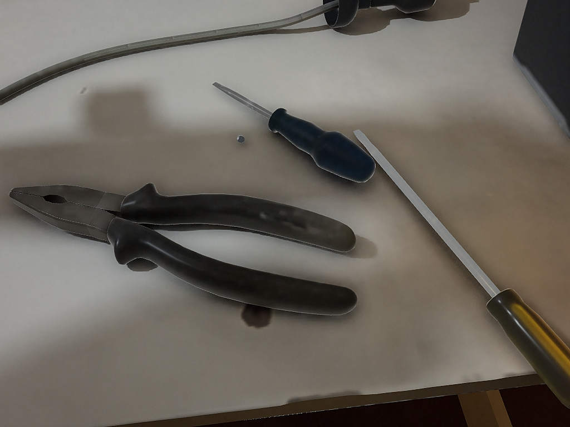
Q: Please report the distance between the lens and the surface at (21, 4).
A: 47.1 cm
Q: Which of the black electrical connector at pixel (335, 11) and the pliers at pixel (82, 208) is at the greater distance from the camera?
A: the black electrical connector
Q: How far does the camera sit from the blue handled screwdriver at pixel (360, 168)?
A: 33.8 cm
Q: Depth check: which is nearer the camera, the surface at (554, 361) or the surface at (92, 264)?
A: the surface at (554, 361)
Q: From this vantage point, how far off is the surface at (360, 207)?
A: 34.7 cm
Q: What's the distance from my viewpoint to the surface at (180, 60)?
A: 43.0 cm
